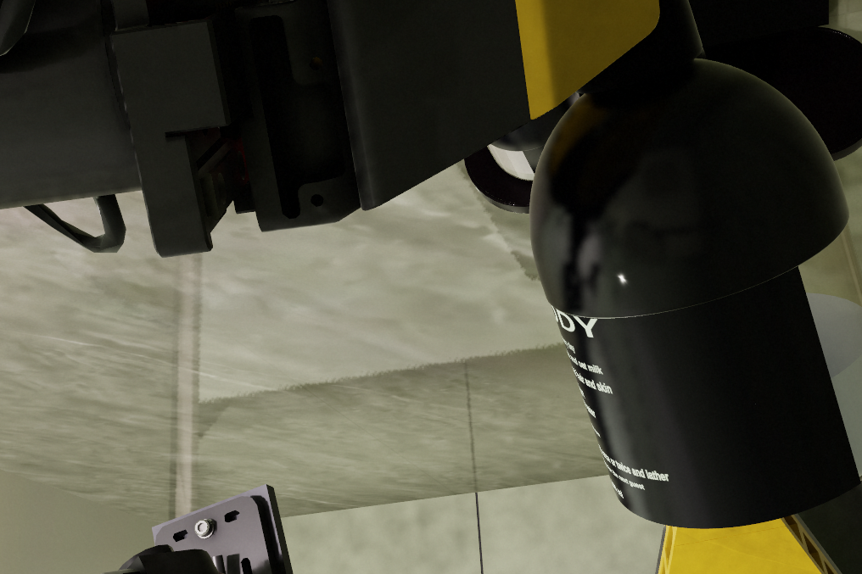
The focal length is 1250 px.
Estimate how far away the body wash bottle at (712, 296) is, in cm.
25.8
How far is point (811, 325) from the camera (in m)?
0.25
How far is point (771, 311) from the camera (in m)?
0.24
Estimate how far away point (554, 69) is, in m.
0.23
